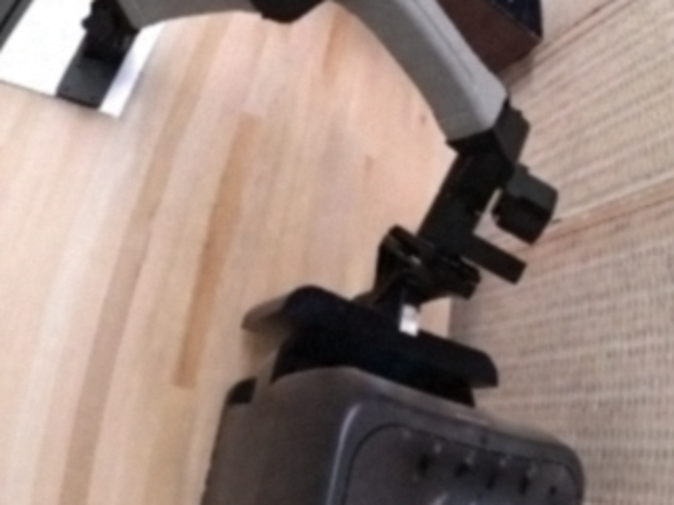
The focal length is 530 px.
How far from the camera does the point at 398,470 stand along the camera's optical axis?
1.160ft

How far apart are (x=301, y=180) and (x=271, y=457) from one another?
44.6 centimetres

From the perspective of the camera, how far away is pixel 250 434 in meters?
0.48

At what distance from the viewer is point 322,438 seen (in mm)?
354

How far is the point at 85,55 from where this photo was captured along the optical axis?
648mm

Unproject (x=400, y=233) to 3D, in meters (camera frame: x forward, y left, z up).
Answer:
(0.601, -0.072, 0.022)

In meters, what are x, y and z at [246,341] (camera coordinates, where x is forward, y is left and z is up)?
(0.660, 0.115, -0.111)

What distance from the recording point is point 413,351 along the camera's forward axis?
1.870 ft

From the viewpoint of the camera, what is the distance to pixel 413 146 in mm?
884

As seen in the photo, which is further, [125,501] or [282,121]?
[282,121]

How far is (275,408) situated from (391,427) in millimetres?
124

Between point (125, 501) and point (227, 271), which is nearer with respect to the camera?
point (125, 501)

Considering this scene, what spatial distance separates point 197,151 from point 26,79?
26.6cm

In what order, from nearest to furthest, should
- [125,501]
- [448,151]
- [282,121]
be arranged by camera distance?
[125,501] → [282,121] → [448,151]

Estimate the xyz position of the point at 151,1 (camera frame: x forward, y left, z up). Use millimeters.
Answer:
(528, 206, 285)

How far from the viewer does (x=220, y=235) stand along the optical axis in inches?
27.00

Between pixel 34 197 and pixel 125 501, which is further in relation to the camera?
pixel 34 197

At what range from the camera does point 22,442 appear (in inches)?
19.73

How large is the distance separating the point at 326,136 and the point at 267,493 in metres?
0.56

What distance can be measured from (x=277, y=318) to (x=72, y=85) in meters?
0.42

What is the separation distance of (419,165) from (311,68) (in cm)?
24.0

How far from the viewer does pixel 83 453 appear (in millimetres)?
530

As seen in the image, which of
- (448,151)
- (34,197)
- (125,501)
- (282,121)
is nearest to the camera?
(125,501)
